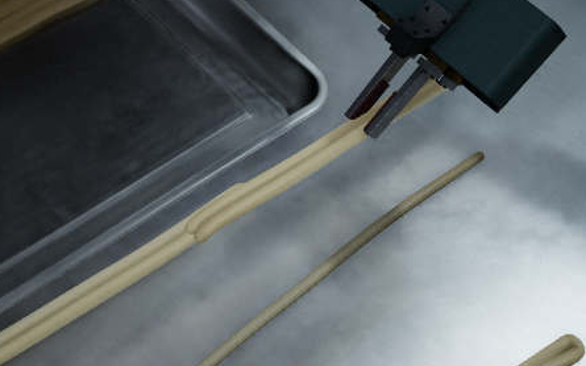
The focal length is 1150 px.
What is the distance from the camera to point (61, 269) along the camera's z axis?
884 mm

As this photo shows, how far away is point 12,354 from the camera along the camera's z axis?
87.7 centimetres

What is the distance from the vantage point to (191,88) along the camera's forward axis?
41.69 inches

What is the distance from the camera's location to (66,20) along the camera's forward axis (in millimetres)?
1086

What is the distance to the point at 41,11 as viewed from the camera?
1079mm

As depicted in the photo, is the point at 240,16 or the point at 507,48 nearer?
the point at 507,48

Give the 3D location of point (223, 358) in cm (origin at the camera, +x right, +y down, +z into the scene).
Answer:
(-5.4, 13.7, 89.8)

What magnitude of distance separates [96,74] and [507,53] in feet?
1.281

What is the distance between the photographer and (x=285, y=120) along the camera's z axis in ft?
3.274

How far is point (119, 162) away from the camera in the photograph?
1000 millimetres

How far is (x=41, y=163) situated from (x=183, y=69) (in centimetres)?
16.7

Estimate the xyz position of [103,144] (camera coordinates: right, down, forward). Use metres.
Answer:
(-0.166, -0.034, 1.009)

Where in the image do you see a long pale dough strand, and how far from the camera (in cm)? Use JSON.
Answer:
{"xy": [314, 275], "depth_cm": 94.9}

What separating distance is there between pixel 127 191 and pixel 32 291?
0.483ft

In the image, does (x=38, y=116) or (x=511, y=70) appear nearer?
(x=511, y=70)

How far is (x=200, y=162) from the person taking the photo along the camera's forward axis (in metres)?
1.014

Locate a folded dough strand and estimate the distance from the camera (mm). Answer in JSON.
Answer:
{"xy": [307, 162], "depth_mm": 889}

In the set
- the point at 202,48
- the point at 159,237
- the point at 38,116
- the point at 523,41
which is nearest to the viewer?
the point at 523,41

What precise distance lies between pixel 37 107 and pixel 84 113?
4.2cm
